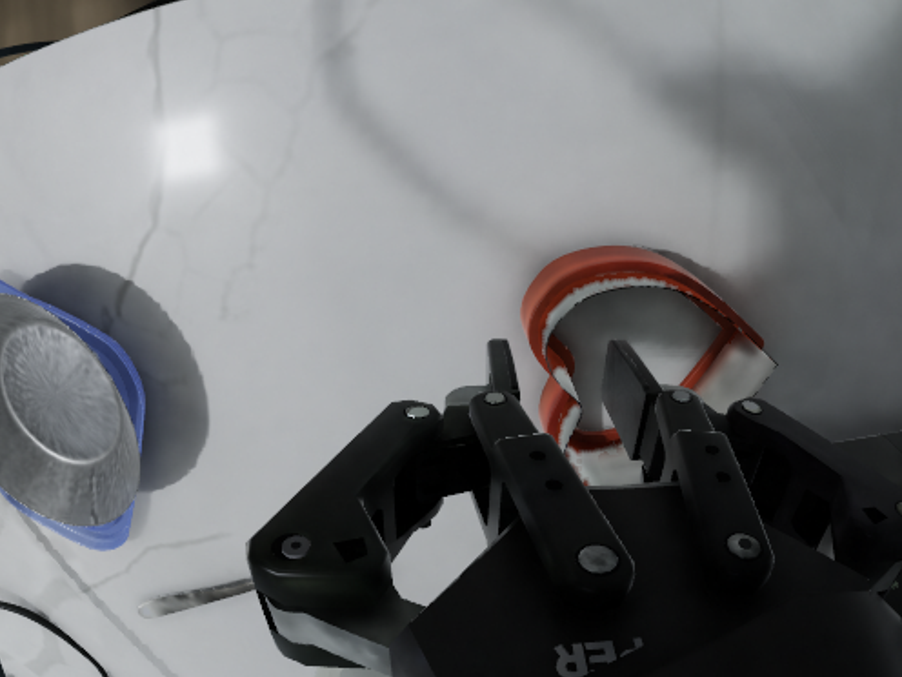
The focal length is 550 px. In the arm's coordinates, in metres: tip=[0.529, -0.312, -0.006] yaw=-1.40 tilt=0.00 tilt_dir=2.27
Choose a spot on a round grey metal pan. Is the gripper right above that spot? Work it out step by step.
Round grey metal pan: pixel (24, 439)
Where the gripper would land: (536, 321)
Offset right in the picture ~ -0.274 m
Offset up in the picture ~ -0.067 m
Picture right, in the arm's axes = (cos(yaw), sin(yaw)) = (cos(-1.40), sin(-1.40)) = (0.170, -0.985)
Picture up, in the arm's axes = (-sin(yaw), cos(yaw)) = (0.985, 0.170)
Move = offset right * picture right + offset up * picture up = -0.274 * (0.170, -0.985) + (-0.067) * (0.985, 0.170) = (-0.113, 0.259) m
Goal = tip + move = (0.529, -0.312) + (-0.113, 0.259) = (0.416, -0.053) m
Length of the move = sqrt((-0.113)**2 + 0.259**2) = 0.283 m
Lined up (within 0.02 m)? 0.283 >= 0.02, so no
